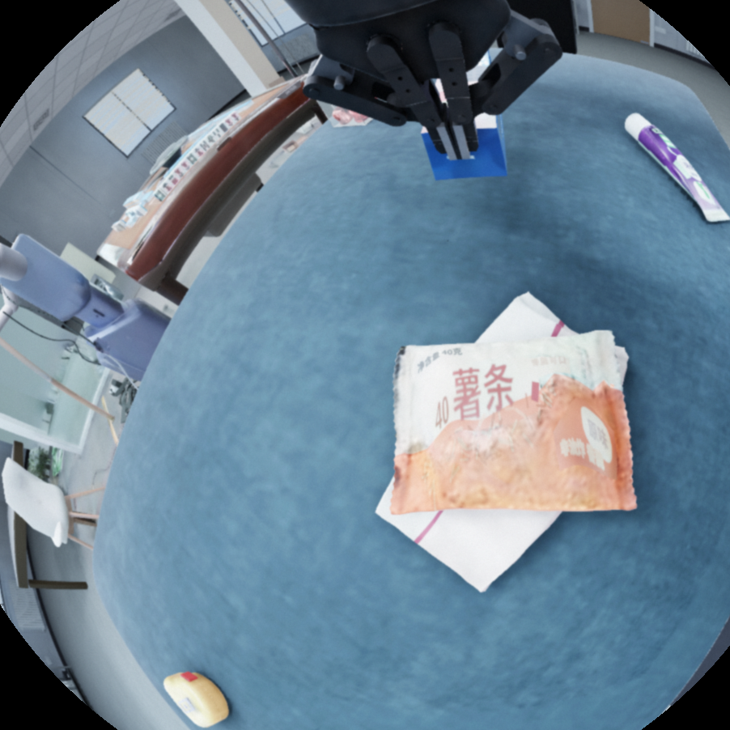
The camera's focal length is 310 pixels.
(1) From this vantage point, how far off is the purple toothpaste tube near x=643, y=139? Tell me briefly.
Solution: I'd say 0.178 m.
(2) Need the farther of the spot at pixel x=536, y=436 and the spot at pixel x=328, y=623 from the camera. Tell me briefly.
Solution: The spot at pixel x=328, y=623 is the more distant one.
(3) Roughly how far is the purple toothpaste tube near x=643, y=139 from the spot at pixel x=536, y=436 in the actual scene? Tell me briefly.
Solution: The distance is about 0.380 m.
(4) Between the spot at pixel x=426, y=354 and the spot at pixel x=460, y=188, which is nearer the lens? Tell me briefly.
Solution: Going with the spot at pixel x=426, y=354.
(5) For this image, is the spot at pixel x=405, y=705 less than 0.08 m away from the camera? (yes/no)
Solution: No.
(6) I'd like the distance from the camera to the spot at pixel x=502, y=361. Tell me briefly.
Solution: 0.148 m or so.
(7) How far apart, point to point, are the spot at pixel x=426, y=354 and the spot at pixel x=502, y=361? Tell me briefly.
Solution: Straight line: 0.045 m.
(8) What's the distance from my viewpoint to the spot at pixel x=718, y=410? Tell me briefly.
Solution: Estimated at 0.112 m.
